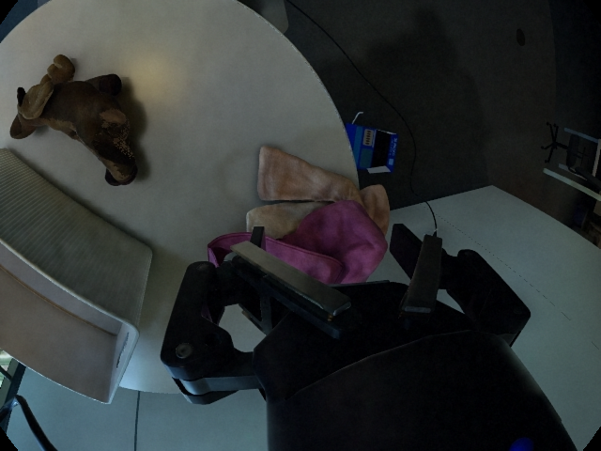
The point at column 60, row 146 lies at a distance from the brown plush toy at column 62, row 103 of about 10.2 cm.
Of the point at column 197, row 263 and the brown plush toy at column 62, row 103, the camera is closer to the point at column 197, row 263.
The camera sees the point at column 111, row 115 at a depth of 19.8 cm.
The range from the camera to the point at column 470, row 236 is 139.9 cm.
Of the point at column 211, row 102 and the point at column 76, row 303, the shallower in depth is the point at column 211, row 102.
The depth of the point at column 60, row 146 is 22.1 cm.
The range from the camera to the point at column 104, row 215 is 28.9 cm.
